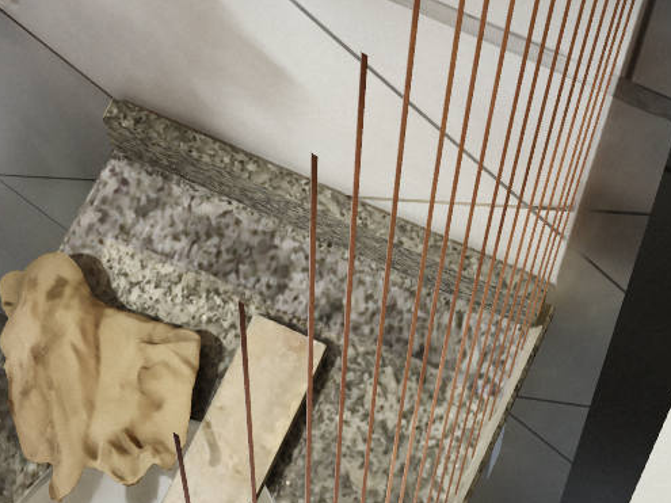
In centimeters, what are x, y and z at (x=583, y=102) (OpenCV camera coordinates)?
(17.8, -10.7, 184.5)

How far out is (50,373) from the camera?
86.61 inches

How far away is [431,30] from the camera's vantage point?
72.80 inches

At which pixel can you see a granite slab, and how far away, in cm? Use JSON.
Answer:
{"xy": [205, 153], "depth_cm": 225.1}

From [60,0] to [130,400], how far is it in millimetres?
351

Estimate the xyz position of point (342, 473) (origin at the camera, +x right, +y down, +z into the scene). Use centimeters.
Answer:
(0.6, 19.2, 223.0)

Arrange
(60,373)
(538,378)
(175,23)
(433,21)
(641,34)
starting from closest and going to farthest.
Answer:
(641,34) < (433,21) < (175,23) < (60,373) < (538,378)

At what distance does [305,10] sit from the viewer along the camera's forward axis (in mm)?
1918

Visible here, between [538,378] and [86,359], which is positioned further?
[538,378]

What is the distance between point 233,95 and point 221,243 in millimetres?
194

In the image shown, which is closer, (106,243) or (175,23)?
(175,23)

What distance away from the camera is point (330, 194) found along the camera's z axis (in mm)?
2238

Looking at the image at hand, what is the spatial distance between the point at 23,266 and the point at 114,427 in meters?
0.783

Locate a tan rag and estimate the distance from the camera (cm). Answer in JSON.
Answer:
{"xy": [76, 393], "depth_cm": 220.4}

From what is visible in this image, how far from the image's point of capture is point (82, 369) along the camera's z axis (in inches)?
86.67

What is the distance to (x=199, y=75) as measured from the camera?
7.028 feet

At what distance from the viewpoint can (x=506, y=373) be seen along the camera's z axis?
2258mm

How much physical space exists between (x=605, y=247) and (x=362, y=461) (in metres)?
0.305

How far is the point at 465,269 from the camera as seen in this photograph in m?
2.215
